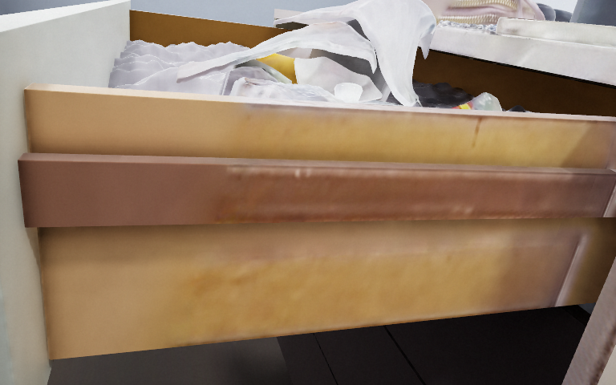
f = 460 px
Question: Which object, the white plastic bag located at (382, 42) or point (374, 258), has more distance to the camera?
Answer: The white plastic bag located at (382, 42).

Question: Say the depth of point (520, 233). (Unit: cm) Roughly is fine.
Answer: 23 centimetres.

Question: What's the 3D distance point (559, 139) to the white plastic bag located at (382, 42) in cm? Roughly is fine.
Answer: 14 centimetres.

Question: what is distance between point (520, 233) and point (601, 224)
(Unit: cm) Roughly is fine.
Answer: 5 centimetres.

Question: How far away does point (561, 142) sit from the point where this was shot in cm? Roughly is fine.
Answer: 22 centimetres.

